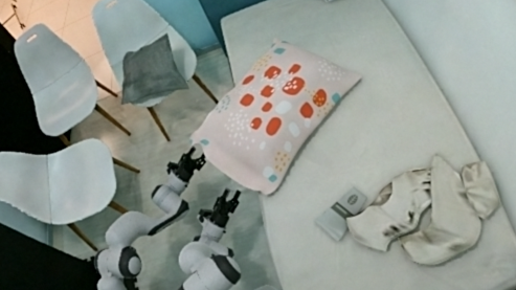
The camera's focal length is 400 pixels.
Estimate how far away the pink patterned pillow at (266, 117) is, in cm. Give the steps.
True size: about 65.2 cm
Opposite edges: (224, 173), (315, 54)
Size in pixels = sqrt((315 - 224)^2 + (173 - 54)^2) = 150 px
Depth = focal length * true size / size in pixels = 400 * 65.2 / 150 = 173.9 cm
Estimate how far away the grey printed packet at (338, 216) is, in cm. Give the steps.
True size: about 20.2 cm
Opposite edges: (326, 231), (360, 191)
Size in pixels = sqrt((360 - 326)^2 + (231 - 191)^2) = 52 px
Depth = focal length * true size / size in pixels = 400 * 20.2 / 52 = 155.4 cm
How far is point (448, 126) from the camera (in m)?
1.610
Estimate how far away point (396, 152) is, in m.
1.601
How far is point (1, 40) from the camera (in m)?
2.068
